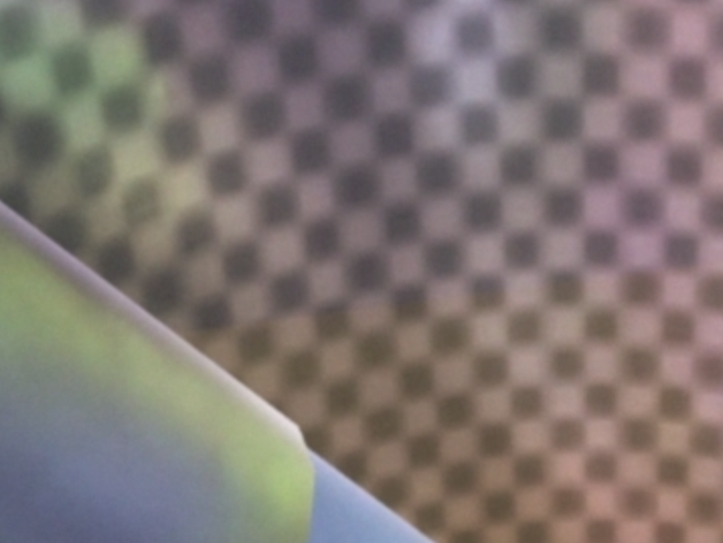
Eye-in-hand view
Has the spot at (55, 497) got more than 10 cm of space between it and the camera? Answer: no
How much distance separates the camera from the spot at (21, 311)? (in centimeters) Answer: Roughly 5.0 cm.
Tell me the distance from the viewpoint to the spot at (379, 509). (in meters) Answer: Its depth is about 0.062 m.
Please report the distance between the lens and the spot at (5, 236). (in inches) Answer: I'd estimate 2.0 in.
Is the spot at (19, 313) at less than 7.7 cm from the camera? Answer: yes
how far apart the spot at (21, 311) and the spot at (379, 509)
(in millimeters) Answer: approx 17 mm
